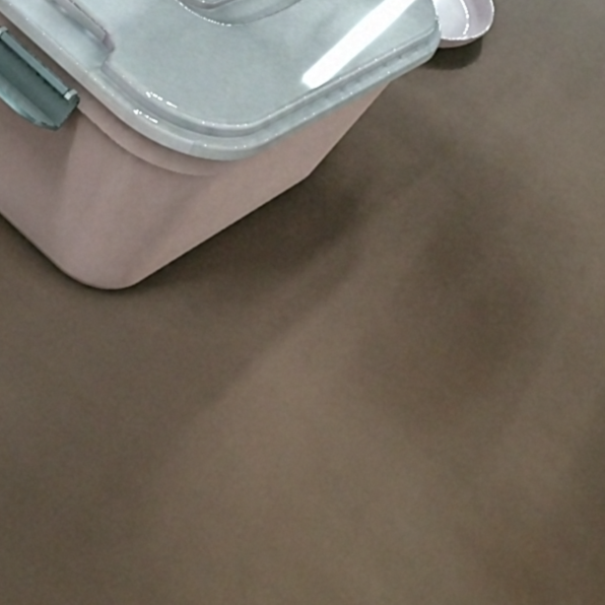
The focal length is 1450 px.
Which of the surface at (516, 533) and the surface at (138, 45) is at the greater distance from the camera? the surface at (516, 533)
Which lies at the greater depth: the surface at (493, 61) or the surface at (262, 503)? the surface at (493, 61)
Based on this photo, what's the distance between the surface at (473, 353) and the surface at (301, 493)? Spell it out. two hundred twenty-two millimetres
